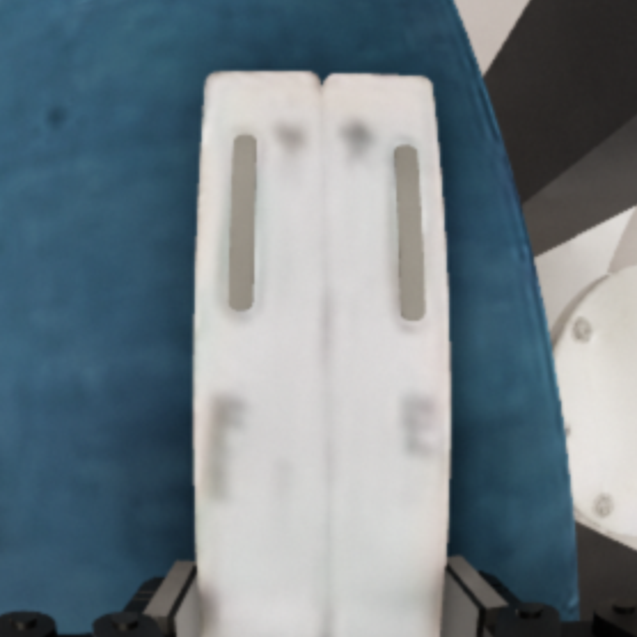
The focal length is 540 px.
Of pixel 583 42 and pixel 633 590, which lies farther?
pixel 633 590

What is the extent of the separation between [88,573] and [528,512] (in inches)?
4.80

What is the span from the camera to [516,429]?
138 millimetres

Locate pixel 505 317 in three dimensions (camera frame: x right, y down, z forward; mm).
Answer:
(50, 0, 141)

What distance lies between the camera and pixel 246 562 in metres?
0.116

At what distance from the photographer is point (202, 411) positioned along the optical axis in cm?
12.0

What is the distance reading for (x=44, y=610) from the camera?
0.415ft

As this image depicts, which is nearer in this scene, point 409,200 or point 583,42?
point 409,200

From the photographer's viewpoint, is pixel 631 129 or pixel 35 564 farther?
pixel 631 129

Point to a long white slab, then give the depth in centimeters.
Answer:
(333,404), 12.1 centimeters

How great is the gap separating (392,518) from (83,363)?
88 mm

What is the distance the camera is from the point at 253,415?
0.393 ft

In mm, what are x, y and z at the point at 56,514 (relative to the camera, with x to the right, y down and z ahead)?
(-71, 54, 130)

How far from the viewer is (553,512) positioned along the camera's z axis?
0.136 meters

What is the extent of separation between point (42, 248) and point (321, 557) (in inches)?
4.32

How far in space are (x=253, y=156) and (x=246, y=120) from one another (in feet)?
0.034

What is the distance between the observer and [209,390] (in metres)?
0.120

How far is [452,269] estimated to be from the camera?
0.142 meters
